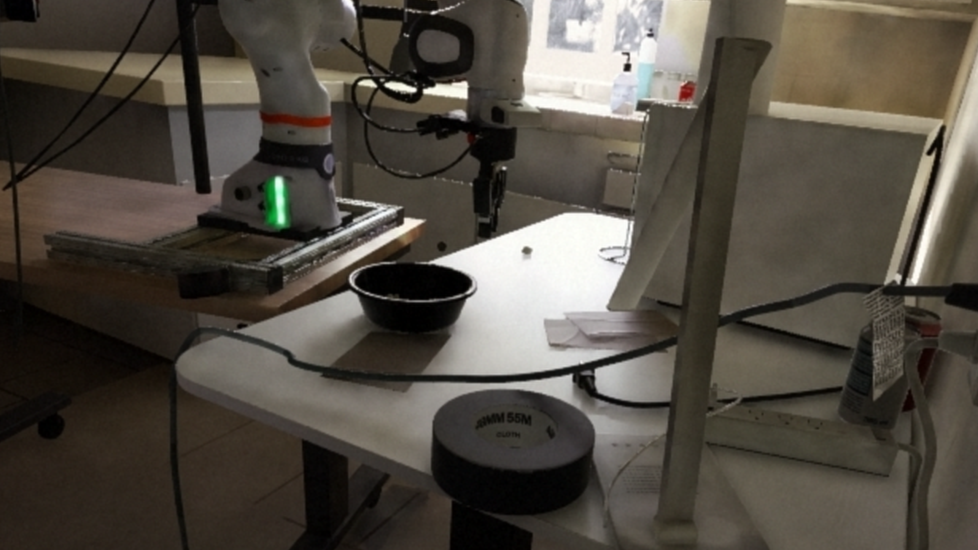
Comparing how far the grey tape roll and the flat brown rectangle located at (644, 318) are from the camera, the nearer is the grey tape roll.
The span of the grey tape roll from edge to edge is 14 centimetres.
